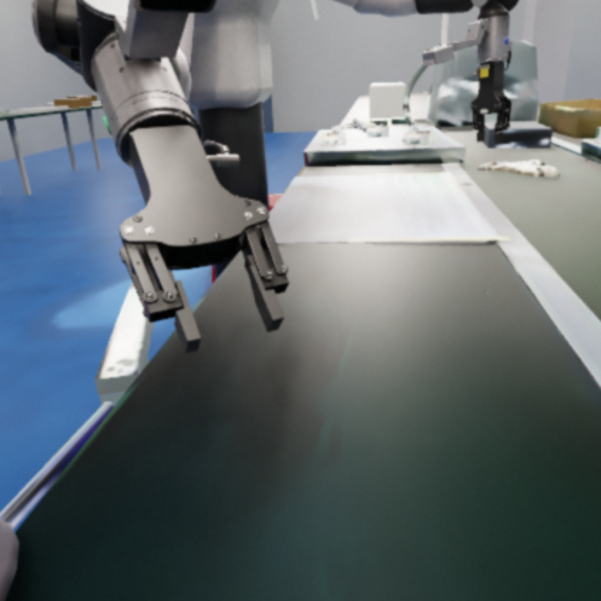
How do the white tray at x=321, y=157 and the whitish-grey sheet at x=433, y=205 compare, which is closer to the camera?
whitish-grey sheet

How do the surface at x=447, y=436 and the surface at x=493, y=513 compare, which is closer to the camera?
surface at x=493, y=513

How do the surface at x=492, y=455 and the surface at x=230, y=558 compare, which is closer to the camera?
surface at x=230, y=558

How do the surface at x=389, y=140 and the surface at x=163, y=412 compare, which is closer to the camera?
surface at x=163, y=412

